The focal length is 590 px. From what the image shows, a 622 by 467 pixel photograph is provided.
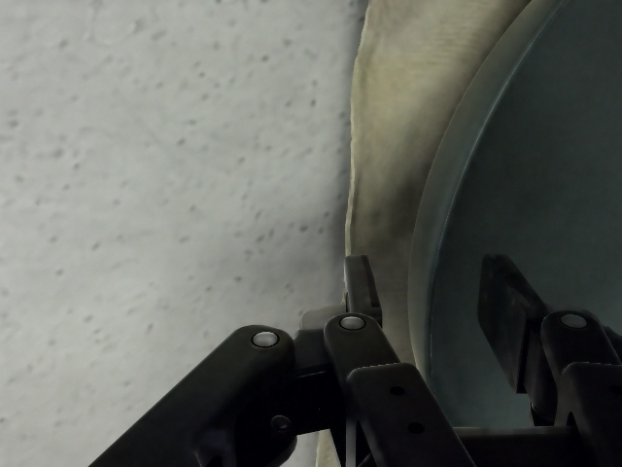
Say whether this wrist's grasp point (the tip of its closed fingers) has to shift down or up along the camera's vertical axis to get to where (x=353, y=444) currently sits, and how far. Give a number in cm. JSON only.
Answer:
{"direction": "down", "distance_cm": 2.2}

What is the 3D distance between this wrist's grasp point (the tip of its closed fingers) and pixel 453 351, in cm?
5.7

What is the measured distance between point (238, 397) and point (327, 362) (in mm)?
23

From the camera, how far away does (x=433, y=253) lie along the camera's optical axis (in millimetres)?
161

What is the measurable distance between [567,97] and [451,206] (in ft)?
0.239

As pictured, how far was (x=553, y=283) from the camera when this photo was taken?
0.223m

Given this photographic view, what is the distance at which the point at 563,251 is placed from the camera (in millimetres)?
219

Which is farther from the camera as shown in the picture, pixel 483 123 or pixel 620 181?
pixel 620 181

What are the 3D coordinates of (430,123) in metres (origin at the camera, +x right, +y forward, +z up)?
(0.039, 0.193, 0.036)

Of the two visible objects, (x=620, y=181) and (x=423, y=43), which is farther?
(x=620, y=181)

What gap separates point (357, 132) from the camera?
7.13 inches

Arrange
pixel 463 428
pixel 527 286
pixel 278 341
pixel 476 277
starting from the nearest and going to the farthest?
1. pixel 463 428
2. pixel 278 341
3. pixel 527 286
4. pixel 476 277

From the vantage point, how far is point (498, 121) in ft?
0.619

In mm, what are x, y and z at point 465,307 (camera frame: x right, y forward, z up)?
(55, 210, -26)

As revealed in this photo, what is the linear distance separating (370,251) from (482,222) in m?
0.039

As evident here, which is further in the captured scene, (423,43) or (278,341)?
(423,43)

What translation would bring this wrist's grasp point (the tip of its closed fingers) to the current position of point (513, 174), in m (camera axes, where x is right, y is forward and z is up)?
(0.036, 0.028, 0.034)

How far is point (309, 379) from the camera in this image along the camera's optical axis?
0.388ft

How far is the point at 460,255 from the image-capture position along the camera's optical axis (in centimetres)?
20.1

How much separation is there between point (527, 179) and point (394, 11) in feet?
0.242

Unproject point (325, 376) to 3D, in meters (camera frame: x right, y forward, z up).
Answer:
(0.003, 0.119, -0.029)

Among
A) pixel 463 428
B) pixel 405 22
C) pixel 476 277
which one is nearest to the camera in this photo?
pixel 463 428

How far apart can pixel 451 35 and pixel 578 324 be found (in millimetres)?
101

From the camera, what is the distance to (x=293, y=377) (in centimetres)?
11.7

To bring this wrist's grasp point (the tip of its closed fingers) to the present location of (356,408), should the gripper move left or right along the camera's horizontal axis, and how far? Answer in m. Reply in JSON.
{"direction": "left", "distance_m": 0.025}

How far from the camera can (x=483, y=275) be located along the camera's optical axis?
0.166 metres

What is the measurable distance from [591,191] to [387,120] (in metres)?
0.085
